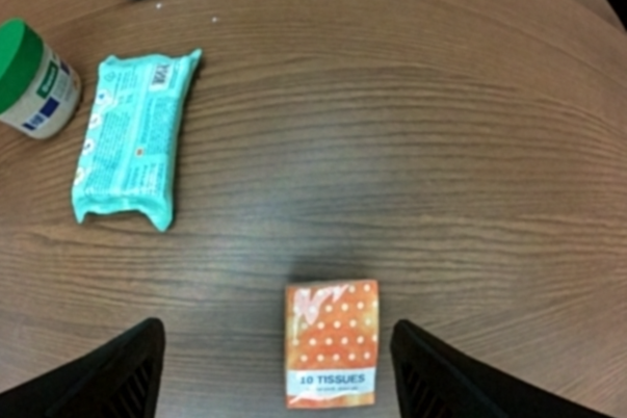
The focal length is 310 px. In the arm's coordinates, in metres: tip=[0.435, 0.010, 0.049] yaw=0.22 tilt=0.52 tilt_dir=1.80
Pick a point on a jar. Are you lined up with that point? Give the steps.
Jar: at (53, 76)
Going straight down, the gripper lands at: (279, 299)
Gap right in the picture ≈ -0.161 m
Gap up in the picture ≈ 0.148 m
Picture right, in the arm's axes = (cos(yaw), sin(yaw)) = (cos(0.22), sin(0.22)) = (0.976, 0.218)
Picture up, in the arm's axes = (-sin(yaw), cos(yaw)) = (-0.218, 0.976)
Move = gap right × picture right + gap up × picture up = -0.161 × (0.976, 0.218) + 0.148 × (-0.218, 0.976) = (-0.189, 0.109) m
Target = tip + move = (0.435, 0.010) + (-0.189, 0.109) = (0.246, 0.119) m
Length of the move = √((-0.189)² + 0.109²) = 0.218 m
Lined up (within 0.02 m)? 0.218 ≥ 0.02, so no
